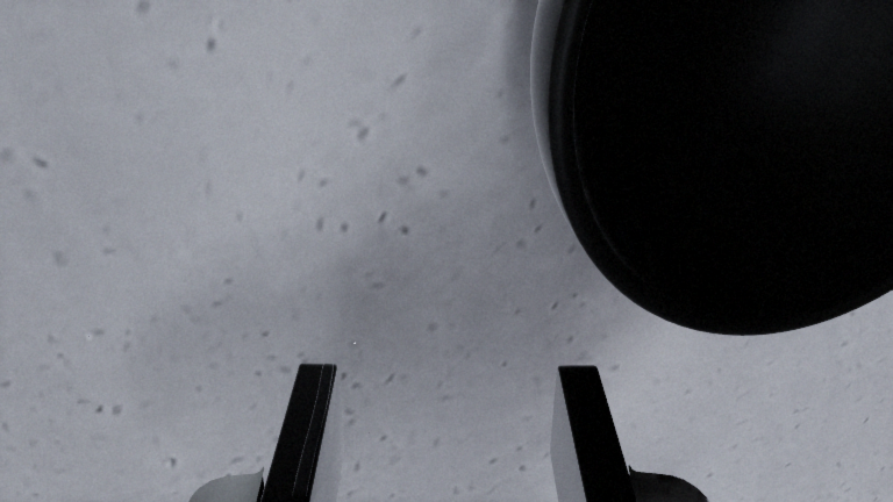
Query: I need to point straight at pixel 126,19. How much left/right, how much up/down?
A: right 6.9 cm; down 6.1 cm B: left 6.9 cm; down 6.1 cm C: right 6.9 cm; up 6.1 cm D: left 6.9 cm; up 6.1 cm
Result: D: left 6.9 cm; up 6.1 cm
Query: What's the hand-relative offset to pixel 720,310?
A: left 5.9 cm; up 0.3 cm; forward 2.7 cm B: right 5.9 cm; up 0.3 cm; forward 2.7 cm
Result: B: right 5.9 cm; up 0.3 cm; forward 2.7 cm
Query: Up or down, going by the wrist camera, to point the end effector at pixel 218,465?
A: down B: up
Result: A: down
